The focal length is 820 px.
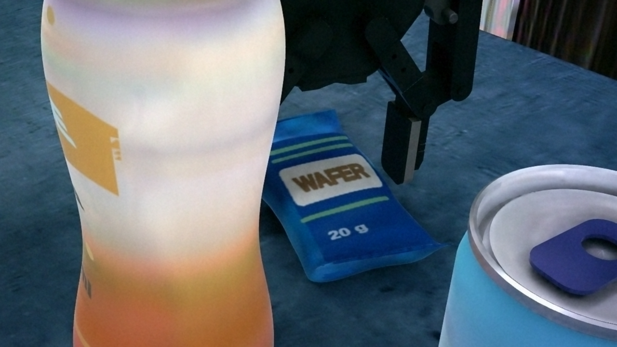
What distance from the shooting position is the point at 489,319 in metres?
0.16

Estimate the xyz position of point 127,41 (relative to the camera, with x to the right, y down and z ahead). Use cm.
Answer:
(-4.5, -3.3, 20.4)

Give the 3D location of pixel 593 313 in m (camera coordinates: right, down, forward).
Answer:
(0.052, 0.026, 0.150)

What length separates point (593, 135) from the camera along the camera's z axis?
49.1cm

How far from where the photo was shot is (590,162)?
46.5 cm

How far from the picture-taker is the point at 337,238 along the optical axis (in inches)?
14.10

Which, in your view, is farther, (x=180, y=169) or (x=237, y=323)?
(x=237, y=323)

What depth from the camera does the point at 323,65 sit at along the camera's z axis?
1.151 feet

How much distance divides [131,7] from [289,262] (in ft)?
0.64

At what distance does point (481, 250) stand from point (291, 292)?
209mm

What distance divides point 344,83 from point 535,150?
162 mm

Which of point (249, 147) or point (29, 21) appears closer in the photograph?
point (249, 147)

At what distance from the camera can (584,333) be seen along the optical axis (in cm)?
14.4

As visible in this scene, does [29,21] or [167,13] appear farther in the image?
[29,21]

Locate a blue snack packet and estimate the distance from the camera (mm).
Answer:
(356, 231), 361 mm

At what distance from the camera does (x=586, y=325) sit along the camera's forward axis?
143 millimetres

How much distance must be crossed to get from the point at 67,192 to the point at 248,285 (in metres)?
0.18

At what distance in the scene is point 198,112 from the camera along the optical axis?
214 mm
